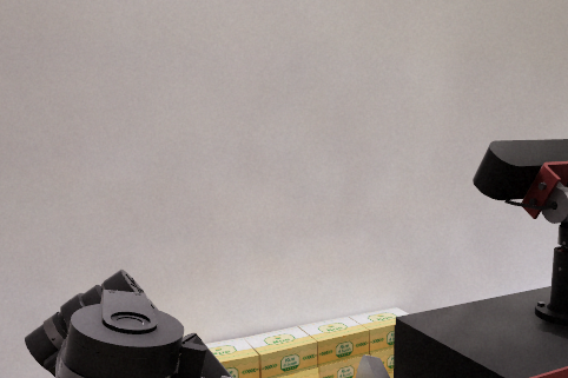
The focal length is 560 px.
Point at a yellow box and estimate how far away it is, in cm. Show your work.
Position in the image: (278, 347)
Edge pixels: (258, 358), (316, 343)
Size in the image = √((316 − 258)² + (358 − 343)²) = 60 px
True size ≈ 14.8 cm
Distance = focal length × true size / size in the image = 560 × 14.8 / 60 = 138.1 cm
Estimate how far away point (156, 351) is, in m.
0.413
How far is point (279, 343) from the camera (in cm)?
132.8
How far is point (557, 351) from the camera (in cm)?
47.0
